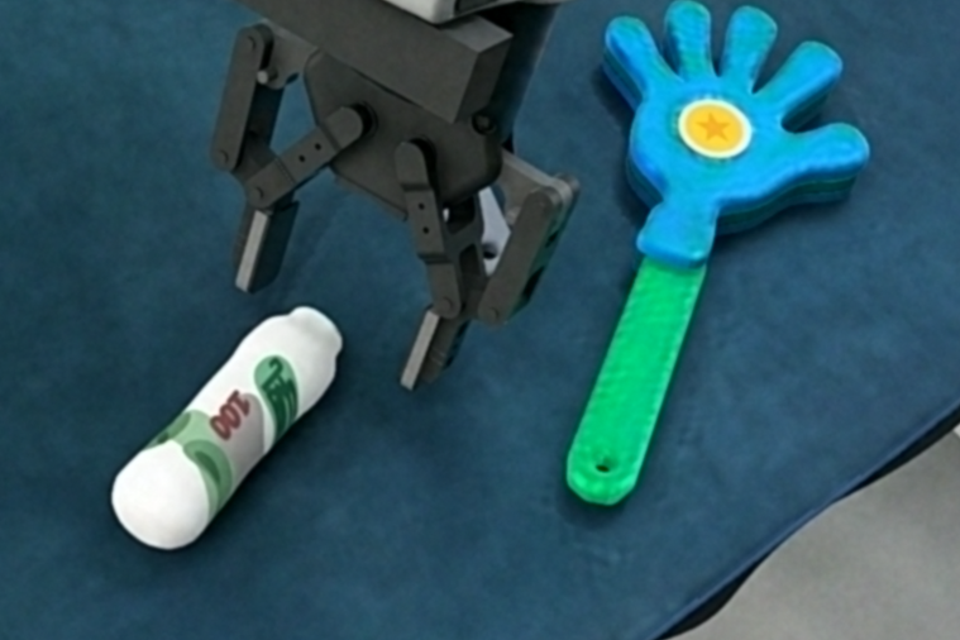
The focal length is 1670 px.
- need width of the white bottle
- around 3.2 cm
- how long the white bottle in real life
- around 11.2 cm
